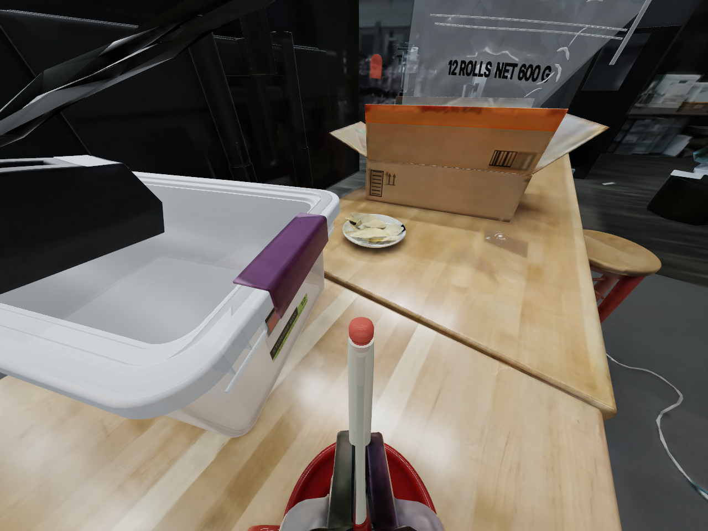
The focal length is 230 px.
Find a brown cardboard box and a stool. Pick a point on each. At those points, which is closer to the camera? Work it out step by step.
Brown cardboard box: pixel (411, 130), depth ≈ 50.5 cm
Stool: pixel (600, 250), depth ≈ 98.6 cm
Depths: 50.5 < 98.6
Closer: brown cardboard box
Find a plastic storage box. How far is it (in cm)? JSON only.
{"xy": [229, 401], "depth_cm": 17.7}
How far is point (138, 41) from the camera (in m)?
0.089
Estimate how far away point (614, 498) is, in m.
0.191
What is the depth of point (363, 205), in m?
0.640
